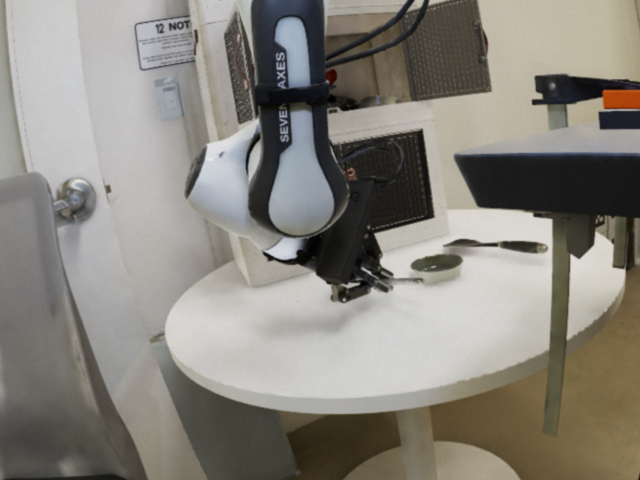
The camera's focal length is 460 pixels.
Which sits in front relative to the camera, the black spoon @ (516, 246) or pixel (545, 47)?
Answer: the black spoon @ (516, 246)
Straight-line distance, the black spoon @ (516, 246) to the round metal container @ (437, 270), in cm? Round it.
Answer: 15 cm
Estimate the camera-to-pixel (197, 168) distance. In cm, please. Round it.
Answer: 50 cm
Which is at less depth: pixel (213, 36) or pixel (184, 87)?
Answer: pixel (213, 36)
